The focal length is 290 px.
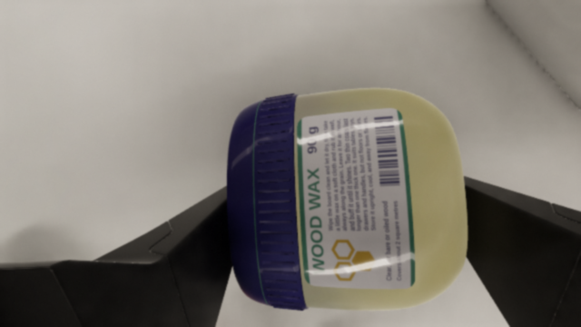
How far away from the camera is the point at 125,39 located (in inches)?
5.74

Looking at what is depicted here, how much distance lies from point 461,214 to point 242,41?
0.396ft

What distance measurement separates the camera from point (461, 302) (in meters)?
0.131

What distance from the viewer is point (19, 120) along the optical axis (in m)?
0.147

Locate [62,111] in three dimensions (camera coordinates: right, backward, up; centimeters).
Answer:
(-11.6, -14.6, 2.6)

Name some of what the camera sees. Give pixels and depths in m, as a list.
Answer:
- rounded container [309, 231]: 0.080 m

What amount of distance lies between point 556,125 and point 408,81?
0.069 metres

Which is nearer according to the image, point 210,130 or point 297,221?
point 297,221

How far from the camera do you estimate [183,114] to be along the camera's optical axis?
0.467 ft

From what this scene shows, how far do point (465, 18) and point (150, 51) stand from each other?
15.4 cm

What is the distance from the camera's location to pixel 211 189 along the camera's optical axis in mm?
140

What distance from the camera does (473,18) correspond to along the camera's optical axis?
0.136 metres

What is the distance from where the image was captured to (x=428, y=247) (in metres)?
0.074

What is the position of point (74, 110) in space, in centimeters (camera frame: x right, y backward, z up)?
(-10.9, -14.6, 2.7)

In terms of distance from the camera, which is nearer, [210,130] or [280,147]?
[280,147]

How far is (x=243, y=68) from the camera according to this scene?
0.464 feet

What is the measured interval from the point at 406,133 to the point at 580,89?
10.9 cm
